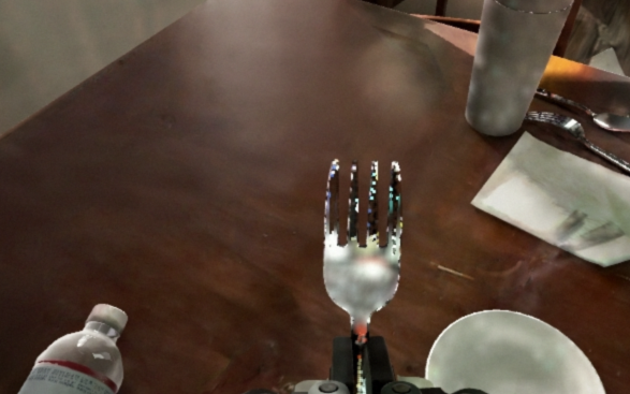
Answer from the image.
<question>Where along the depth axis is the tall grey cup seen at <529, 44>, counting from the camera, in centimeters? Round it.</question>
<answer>52 centimeters</answer>
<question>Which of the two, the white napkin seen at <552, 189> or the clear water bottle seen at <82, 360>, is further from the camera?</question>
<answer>the white napkin</answer>
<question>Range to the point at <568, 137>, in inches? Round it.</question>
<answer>25 inches</answer>
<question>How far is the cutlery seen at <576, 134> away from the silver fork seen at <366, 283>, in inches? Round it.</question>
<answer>21 inches</answer>
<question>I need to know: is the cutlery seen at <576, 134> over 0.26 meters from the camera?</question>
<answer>yes</answer>
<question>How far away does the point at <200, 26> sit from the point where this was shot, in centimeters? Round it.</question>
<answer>83 centimeters</answer>
